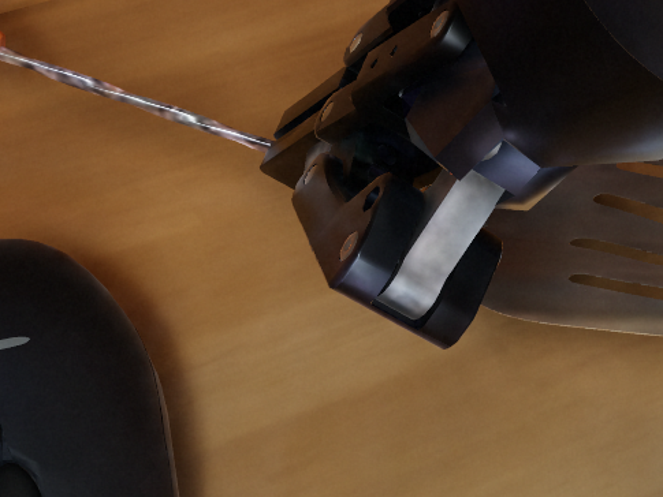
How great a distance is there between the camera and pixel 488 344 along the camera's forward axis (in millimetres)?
384

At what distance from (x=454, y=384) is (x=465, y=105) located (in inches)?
3.88

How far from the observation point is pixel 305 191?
345 mm

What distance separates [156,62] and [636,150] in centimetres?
19.6

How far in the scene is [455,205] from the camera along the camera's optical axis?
0.984ft

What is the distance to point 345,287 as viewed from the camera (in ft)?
0.988

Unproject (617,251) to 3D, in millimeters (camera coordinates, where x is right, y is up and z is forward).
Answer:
(71, -1, 408)

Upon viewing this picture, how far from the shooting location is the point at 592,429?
36.8cm

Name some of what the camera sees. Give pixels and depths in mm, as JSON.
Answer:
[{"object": "metal spatula", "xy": [518, 283], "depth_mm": 386}]

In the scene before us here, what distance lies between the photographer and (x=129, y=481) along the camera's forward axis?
323mm

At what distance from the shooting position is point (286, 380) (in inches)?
14.71

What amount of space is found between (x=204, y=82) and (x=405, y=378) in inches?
4.41

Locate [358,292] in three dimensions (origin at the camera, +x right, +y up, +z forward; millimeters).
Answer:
(5, -8, 302)

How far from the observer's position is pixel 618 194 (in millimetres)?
398
